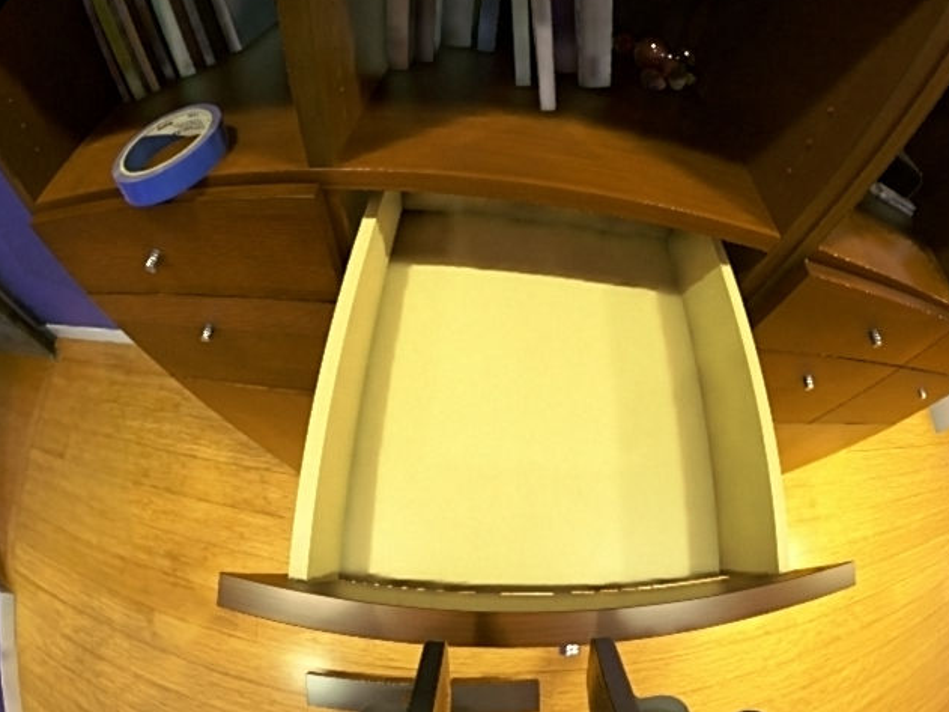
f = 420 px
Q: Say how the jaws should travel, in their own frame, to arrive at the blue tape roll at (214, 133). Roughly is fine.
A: 21 cm left, 25 cm up, 12 cm forward
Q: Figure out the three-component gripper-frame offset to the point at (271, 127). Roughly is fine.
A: 18 cm left, 27 cm up, 16 cm forward
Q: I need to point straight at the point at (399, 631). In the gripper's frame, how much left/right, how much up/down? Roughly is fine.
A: 5 cm left, 2 cm down
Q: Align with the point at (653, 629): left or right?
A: Right
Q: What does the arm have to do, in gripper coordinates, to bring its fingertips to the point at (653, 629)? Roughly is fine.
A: 6 cm right, 3 cm down, 5 cm forward
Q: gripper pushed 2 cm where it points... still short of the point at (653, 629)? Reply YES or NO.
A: YES
